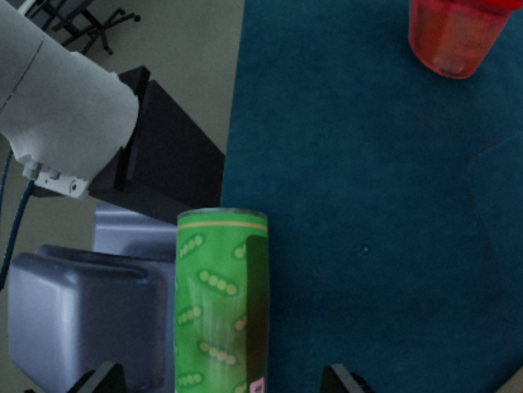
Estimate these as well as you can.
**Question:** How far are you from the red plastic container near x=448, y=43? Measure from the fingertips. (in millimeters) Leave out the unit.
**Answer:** 287

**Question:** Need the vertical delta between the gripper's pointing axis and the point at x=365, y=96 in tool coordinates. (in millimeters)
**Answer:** up 180

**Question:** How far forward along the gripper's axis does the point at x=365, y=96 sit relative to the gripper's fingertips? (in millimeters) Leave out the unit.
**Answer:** 99

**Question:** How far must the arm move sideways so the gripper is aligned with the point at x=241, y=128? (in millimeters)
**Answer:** right 14

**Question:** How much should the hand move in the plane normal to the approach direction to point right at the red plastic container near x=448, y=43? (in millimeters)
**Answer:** right 190; up 214

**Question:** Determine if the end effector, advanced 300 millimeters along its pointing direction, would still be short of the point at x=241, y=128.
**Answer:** nope

